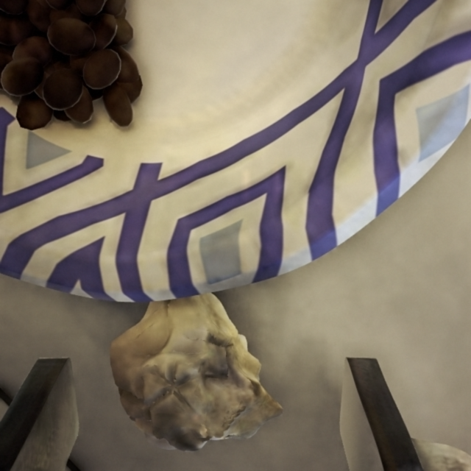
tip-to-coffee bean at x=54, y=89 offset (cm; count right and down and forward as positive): [-3.4, -6.9, +1.2]
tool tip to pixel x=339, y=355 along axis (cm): 2.3
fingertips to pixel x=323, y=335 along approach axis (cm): 2.3
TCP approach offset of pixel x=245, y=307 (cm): 2.6
